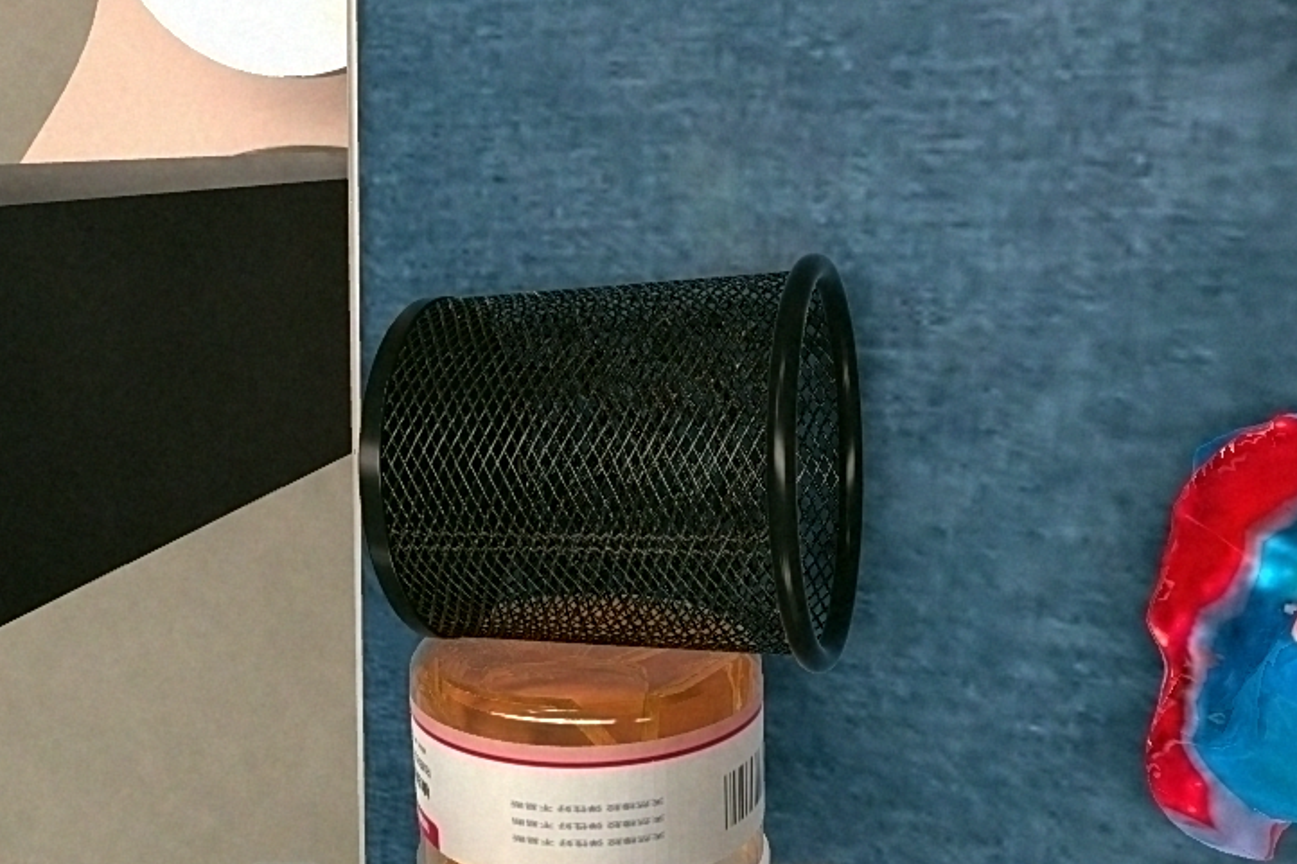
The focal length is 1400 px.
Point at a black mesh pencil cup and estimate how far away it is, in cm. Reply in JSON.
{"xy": [455, 543], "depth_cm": 33.7}
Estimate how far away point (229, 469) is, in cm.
60.6
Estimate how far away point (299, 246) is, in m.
0.64
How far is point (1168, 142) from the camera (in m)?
0.31
